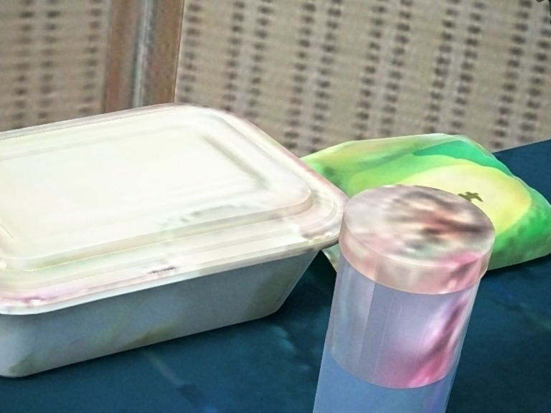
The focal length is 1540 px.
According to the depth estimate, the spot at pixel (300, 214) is 641 mm from the camera.
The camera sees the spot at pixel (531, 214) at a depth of 714 mm.
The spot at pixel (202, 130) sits 692 mm from the camera.
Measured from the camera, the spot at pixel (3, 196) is 618 mm away.
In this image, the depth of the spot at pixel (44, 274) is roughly 575 mm.
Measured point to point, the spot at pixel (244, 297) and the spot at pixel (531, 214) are 153 mm apart.
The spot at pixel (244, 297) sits 644 mm from the camera.
